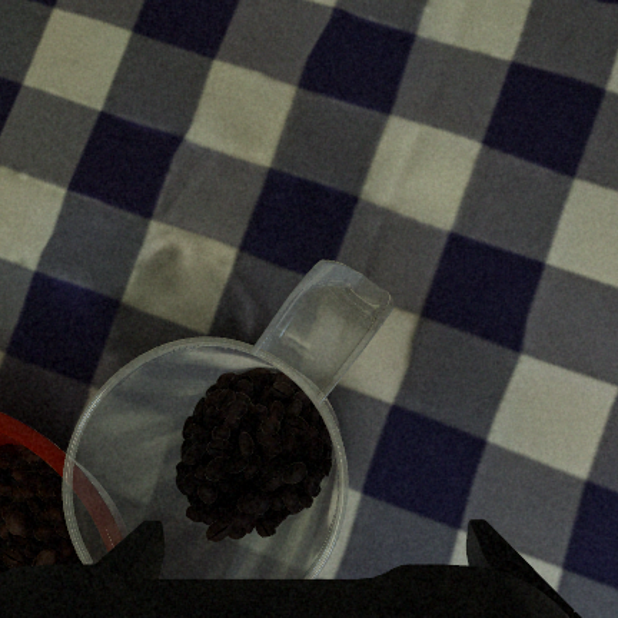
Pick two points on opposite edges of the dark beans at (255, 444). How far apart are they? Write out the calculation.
Actual span ~ 2.4 cm
Opposite edges: (244, 415), (266, 471)
Span in the image = sqrt((266 - 244)**2 + (471 - 415)**2) = 60 px
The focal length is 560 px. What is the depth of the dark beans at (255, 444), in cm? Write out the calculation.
Depth = focal length * actual span / span in the image = 560 * 2.4 / 60 = 22.4 cm
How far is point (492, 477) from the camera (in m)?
0.236
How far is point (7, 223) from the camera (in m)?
0.263
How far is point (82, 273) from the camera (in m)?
0.258
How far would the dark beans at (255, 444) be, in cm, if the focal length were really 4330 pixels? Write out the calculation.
Depth = focal length * actual span / span in the image = 4330 * 2.4 / 60 = 173.2 cm
